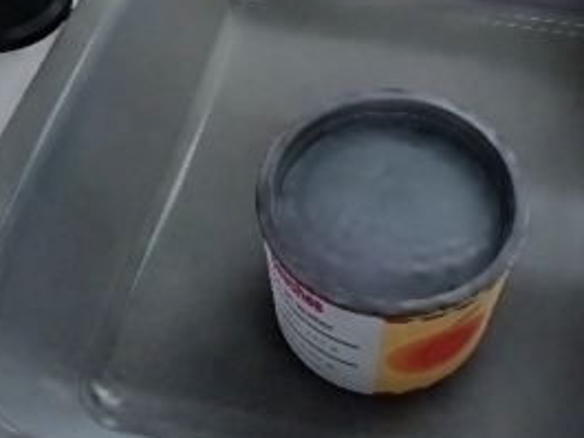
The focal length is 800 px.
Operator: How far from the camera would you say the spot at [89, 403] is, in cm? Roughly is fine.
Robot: 22 centimetres
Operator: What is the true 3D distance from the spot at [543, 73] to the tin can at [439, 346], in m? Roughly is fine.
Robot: 0.13 metres
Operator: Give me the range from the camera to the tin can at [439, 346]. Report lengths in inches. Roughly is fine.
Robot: 8 inches
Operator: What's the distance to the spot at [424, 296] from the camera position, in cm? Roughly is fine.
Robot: 19 centimetres
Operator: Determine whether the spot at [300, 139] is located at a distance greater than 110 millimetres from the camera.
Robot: Yes
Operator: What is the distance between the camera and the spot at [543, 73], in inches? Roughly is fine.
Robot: 11 inches
